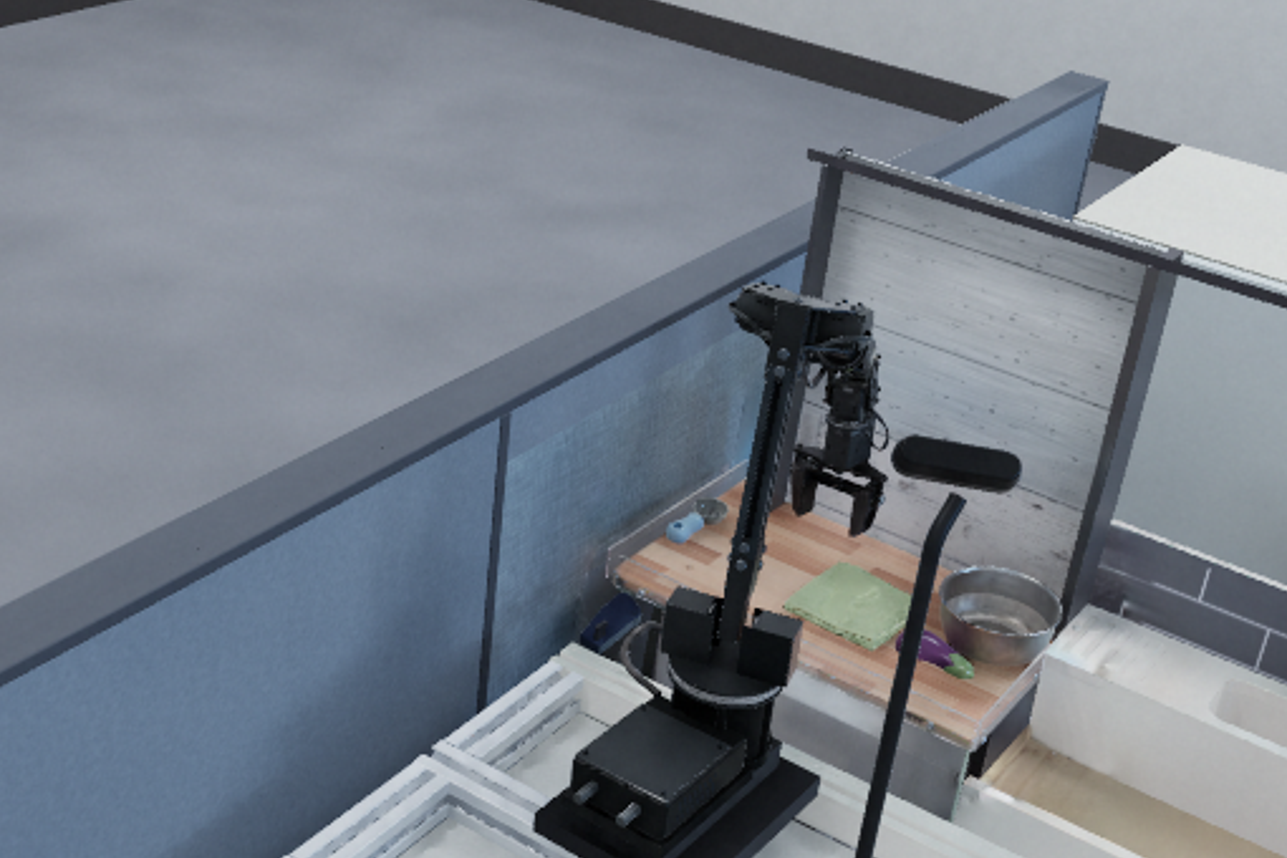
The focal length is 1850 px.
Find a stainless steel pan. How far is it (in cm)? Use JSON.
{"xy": [1005, 599], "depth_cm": 181.5}
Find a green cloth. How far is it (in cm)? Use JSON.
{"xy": [856, 617], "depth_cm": 178.3}
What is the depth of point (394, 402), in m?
3.221
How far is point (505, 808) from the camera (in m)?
1.516
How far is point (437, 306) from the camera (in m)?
3.584
